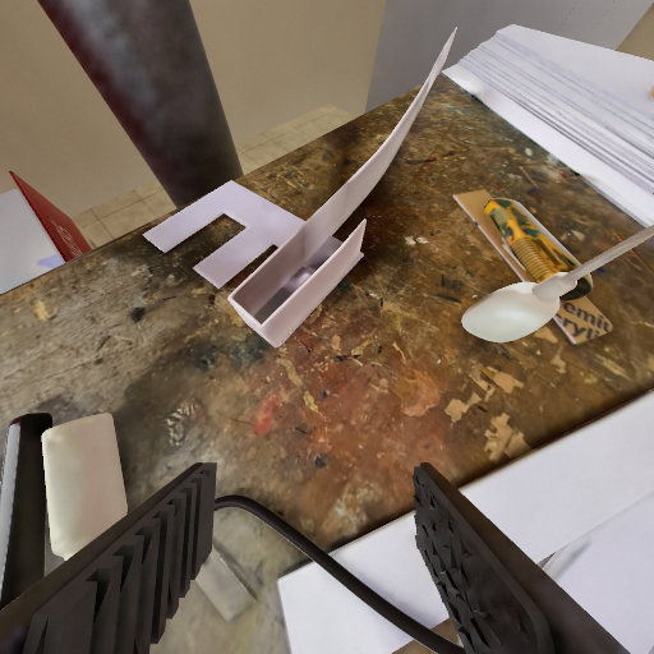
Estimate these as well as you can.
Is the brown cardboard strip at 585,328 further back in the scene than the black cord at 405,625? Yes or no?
Yes
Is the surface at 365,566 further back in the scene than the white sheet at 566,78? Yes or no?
No
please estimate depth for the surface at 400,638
11.5 centimetres from the camera.
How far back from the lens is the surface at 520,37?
46.9 centimetres.
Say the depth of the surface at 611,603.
That's 12.4 centimetres.
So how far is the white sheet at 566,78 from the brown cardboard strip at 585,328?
Best guess: 54.2 centimetres.
